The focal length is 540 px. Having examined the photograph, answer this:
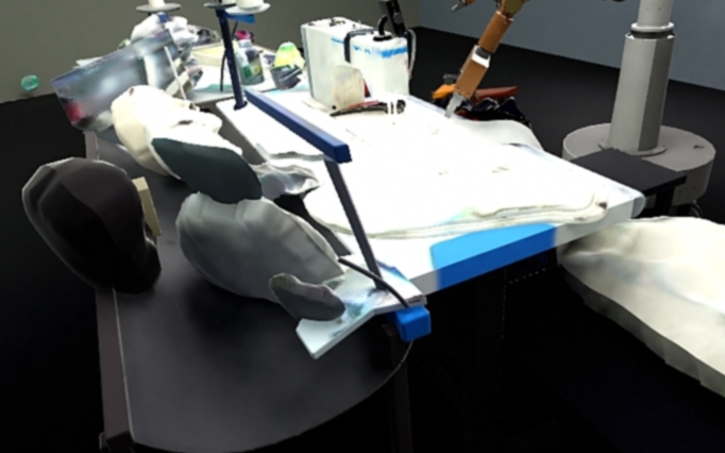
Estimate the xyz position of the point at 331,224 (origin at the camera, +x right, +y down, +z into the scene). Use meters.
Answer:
(-0.055, -0.003, 0.950)

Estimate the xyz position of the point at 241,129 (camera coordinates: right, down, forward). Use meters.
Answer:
(-0.333, -0.268, 1.494)

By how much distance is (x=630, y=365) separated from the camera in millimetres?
1012

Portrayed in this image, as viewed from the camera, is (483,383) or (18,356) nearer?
(483,383)

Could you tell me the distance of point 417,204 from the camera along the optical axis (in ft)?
3.186

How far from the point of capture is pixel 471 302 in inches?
40.85

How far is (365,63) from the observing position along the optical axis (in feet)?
4.277

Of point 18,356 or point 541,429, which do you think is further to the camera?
point 18,356

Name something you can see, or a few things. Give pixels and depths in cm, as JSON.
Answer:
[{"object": "white sewing machine", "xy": [322, 43], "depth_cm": 149.4}, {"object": "thread stand", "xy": [232, 13], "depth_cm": 136.3}]

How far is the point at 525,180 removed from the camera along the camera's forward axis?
101.6 cm

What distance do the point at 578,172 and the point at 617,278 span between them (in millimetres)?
219

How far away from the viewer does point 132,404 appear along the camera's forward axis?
651 millimetres

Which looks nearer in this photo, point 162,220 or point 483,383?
point 483,383

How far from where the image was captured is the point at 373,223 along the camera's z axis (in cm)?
92.6

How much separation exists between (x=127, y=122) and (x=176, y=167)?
26.11 inches

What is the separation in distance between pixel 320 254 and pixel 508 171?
18.61 inches

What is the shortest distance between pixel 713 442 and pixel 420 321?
54.9 cm

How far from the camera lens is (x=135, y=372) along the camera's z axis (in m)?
0.712
